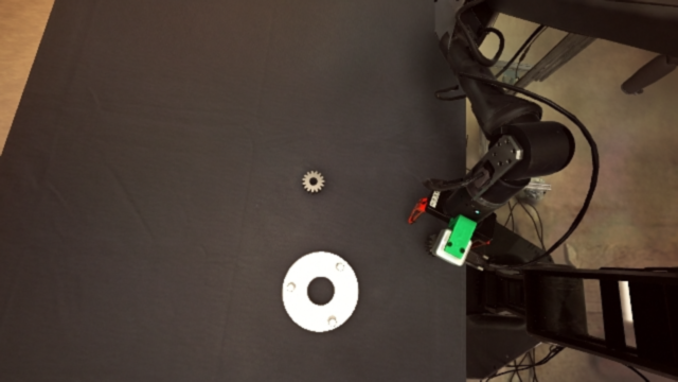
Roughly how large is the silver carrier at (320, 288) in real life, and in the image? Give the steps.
Real size ≈ 13.6 cm
Edges: (320, 252), (320, 330)
Apparent size = 330 − 252 = 78 px
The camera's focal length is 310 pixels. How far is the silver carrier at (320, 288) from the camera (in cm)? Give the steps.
Distance = focal length × real size ÷ apparent size = 310 × 13.6 ÷ 78 = 54.1 cm
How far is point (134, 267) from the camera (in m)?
0.54
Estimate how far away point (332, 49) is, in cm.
67.6
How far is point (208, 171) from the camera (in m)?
0.59
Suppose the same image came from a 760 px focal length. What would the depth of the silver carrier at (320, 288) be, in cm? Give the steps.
Distance = focal length × real size ÷ apparent size = 760 × 13.6 ÷ 78 = 132.5 cm
